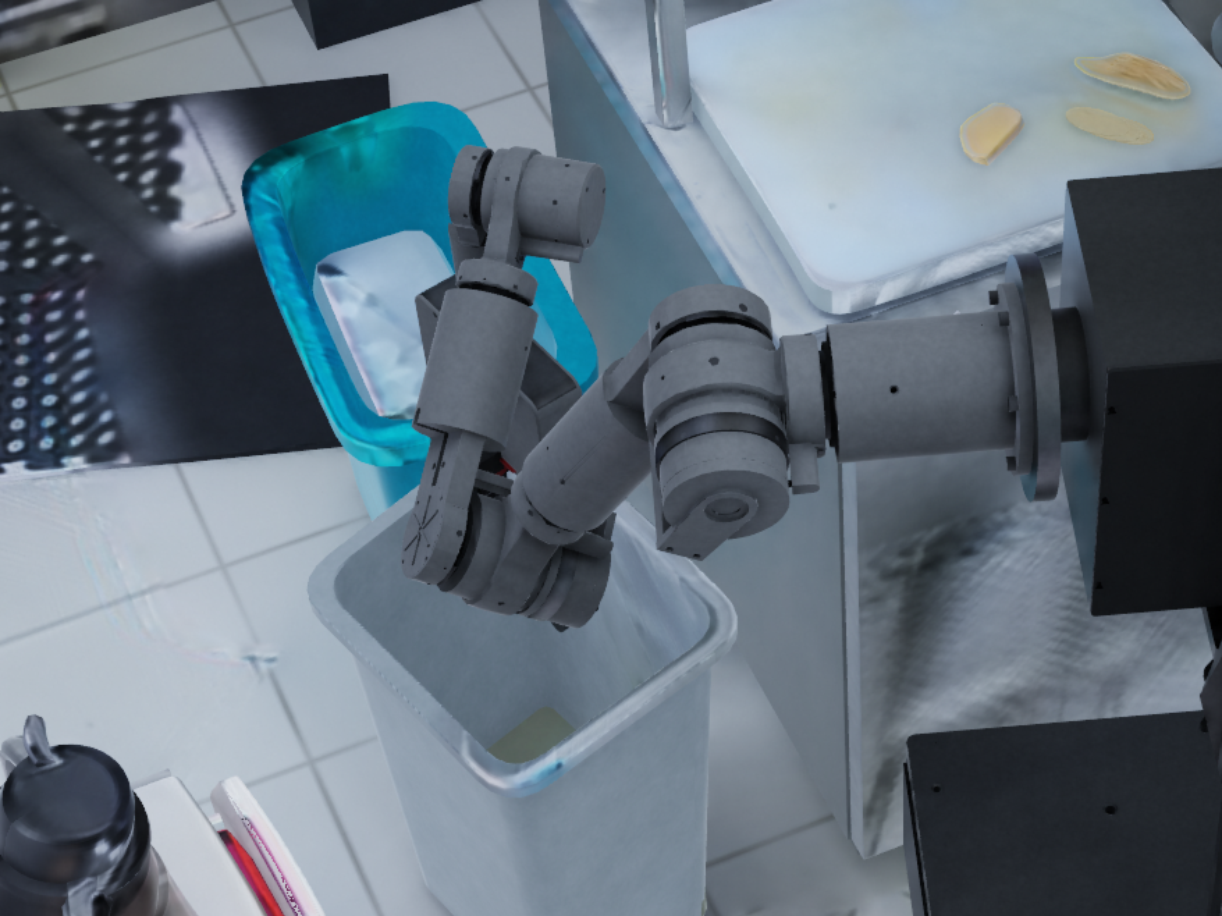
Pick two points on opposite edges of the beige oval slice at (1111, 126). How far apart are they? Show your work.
Actual span ≈ 7.3 cm
Opposite edges: (1066, 112), (1152, 140)
Apparent span = √((1152 - 1066)² + (140 - 112)²) = 90 px
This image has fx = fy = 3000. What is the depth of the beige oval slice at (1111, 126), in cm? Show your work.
Depth = focal length × actual span / apparent span = 3000 × 7.3 / 90 = 243.3 cm
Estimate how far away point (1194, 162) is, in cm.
234.6
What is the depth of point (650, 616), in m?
2.740
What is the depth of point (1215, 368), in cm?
188.5
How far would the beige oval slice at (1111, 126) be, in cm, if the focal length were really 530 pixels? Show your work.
Depth = focal length × actual span / apparent span = 530 × 7.3 / 90 = 43.0 cm
